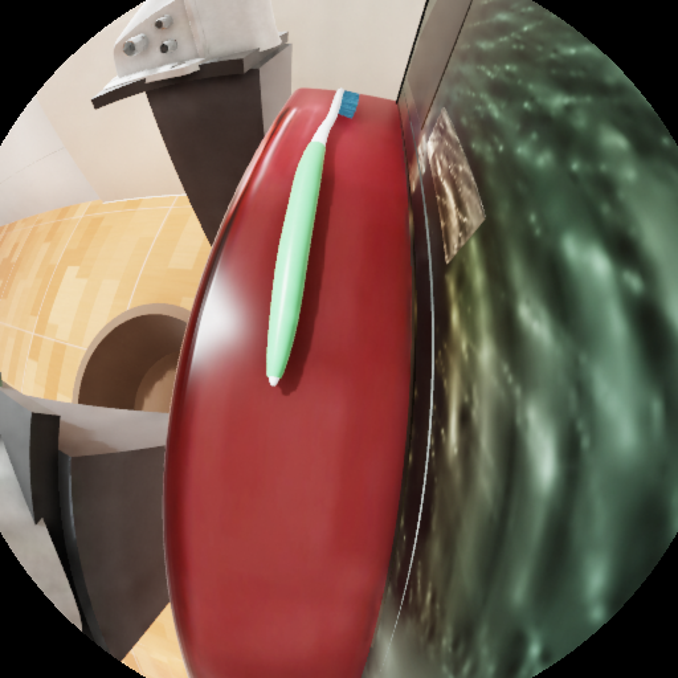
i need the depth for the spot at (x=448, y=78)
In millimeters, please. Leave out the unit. 58
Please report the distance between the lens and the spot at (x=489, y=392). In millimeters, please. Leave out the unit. 42
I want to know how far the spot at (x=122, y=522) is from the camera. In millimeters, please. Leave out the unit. 87
